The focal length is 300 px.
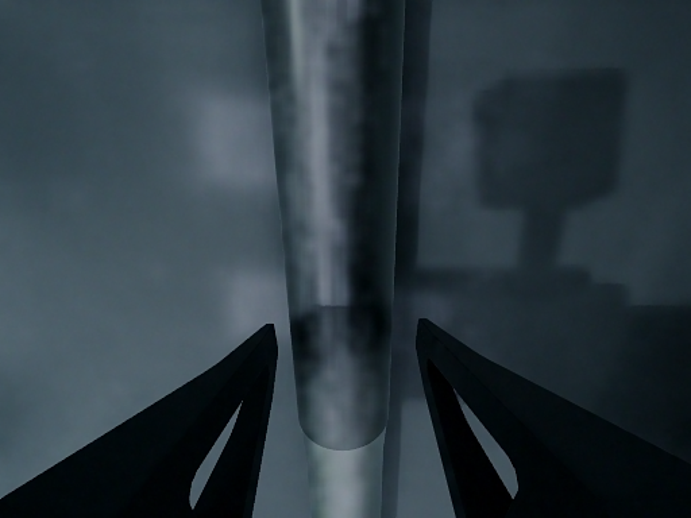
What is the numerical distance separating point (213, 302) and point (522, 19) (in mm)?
164

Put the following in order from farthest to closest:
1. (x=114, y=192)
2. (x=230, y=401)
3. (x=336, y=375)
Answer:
(x=114, y=192) > (x=336, y=375) > (x=230, y=401)

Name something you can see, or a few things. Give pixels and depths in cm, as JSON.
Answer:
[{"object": "silver metal vacuum wand", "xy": [351, 41], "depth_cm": 7.0}]

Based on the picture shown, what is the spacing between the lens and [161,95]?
114mm

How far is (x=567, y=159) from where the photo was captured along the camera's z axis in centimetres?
10.9

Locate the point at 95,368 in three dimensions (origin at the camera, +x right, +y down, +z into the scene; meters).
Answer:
(-0.139, 0.061, 0.165)

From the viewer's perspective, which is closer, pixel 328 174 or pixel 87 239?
pixel 328 174

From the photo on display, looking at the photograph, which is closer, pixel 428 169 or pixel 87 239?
pixel 428 169

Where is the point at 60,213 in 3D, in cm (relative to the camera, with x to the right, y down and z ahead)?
(-12.9, -2.1, 13.4)

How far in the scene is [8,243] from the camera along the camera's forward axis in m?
0.14

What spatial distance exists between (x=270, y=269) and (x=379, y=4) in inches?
3.96

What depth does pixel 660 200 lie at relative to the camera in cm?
11.1

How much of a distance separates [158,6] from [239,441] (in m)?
0.15

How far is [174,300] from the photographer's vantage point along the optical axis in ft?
0.47

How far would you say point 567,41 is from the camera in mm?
97

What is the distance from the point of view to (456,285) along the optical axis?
129 millimetres

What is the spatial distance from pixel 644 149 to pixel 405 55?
91mm

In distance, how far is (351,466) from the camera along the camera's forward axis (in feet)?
0.38
